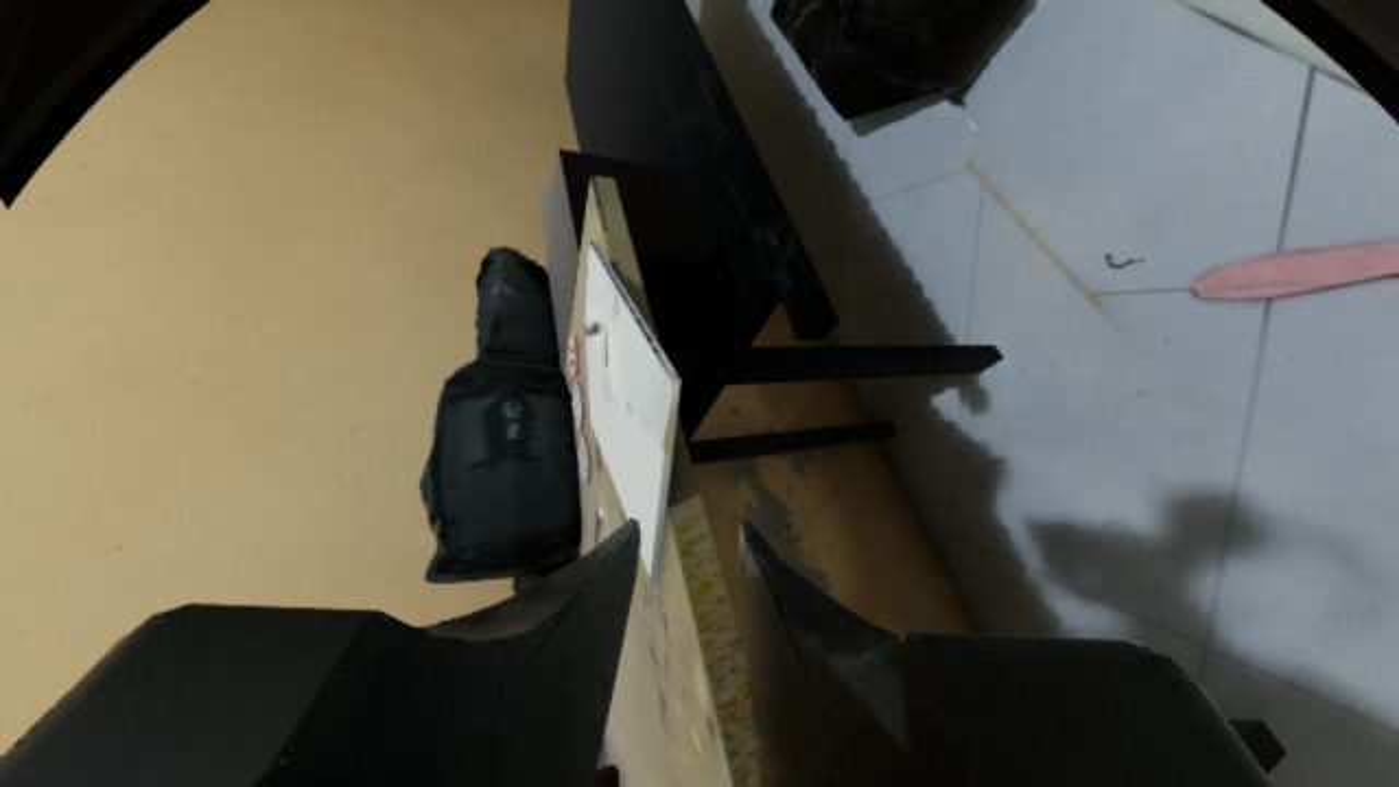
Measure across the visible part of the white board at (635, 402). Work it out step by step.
Actual size ≈ 14.4 cm
Opposite edges: (629, 295), (645, 567)
Size in the image = √((645 - 629)² + (567 - 295)²) = 272 px
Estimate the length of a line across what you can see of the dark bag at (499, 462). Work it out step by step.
Actual size ≈ 22.9 cm
Opposite edges: (499, 362), (499, 579)
Size in the image = 579 - 362 = 217 px
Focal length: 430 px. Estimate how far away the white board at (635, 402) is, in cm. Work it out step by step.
Distance from the camera = focal length × actual size / size in the image = 430 × 14.4 / 272 = 22.8 cm
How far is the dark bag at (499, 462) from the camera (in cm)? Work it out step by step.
Distance from the camera = focal length × actual size / size in the image = 430 × 22.9 / 217 = 45.4 cm
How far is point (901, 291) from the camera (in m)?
0.835
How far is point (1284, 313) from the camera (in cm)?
42.9
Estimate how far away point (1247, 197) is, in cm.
44.6
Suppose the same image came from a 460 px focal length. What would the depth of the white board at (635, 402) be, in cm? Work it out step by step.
Distance from the camera = focal length × actual size / size in the image = 460 × 14.4 / 272 = 24.4 cm
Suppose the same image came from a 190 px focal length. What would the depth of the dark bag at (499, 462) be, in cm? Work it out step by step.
Distance from the camera = focal length × actual size / size in the image = 190 × 22.9 / 217 = 20.1 cm
